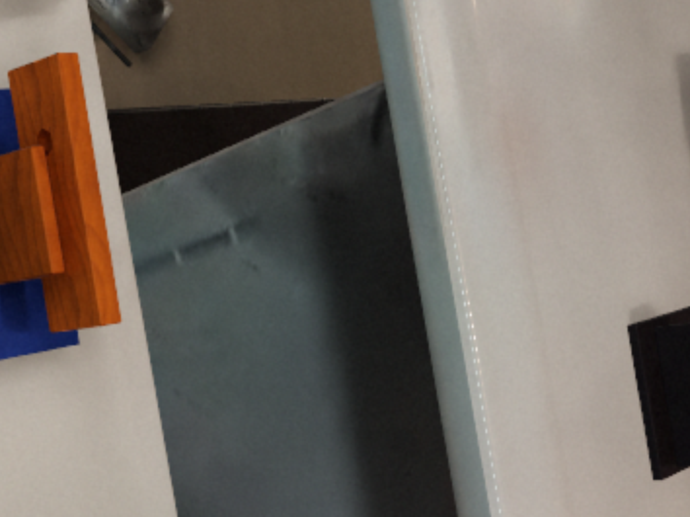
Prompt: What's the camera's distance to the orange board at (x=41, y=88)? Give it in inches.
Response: The orange board at (x=41, y=88) appears at a camera distance of 15.9 inches.

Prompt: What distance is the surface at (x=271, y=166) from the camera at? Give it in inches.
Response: In this image, the depth of the surface at (x=271, y=166) is roughly 34.8 inches.

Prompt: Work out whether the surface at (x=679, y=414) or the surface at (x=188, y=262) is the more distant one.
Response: Of the surface at (x=679, y=414) and the surface at (x=188, y=262), the one sitting further away is the surface at (x=188, y=262).

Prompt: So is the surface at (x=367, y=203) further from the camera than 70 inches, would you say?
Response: no

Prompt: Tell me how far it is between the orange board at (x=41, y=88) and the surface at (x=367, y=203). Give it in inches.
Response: A string stretched from the orange board at (x=41, y=88) to the surface at (x=367, y=203) would measure 17.2 inches.

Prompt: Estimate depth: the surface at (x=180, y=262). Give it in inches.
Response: The surface at (x=180, y=262) appears at a camera distance of 37.5 inches.

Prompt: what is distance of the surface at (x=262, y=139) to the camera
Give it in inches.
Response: The camera sees the surface at (x=262, y=139) at a depth of 35.2 inches.

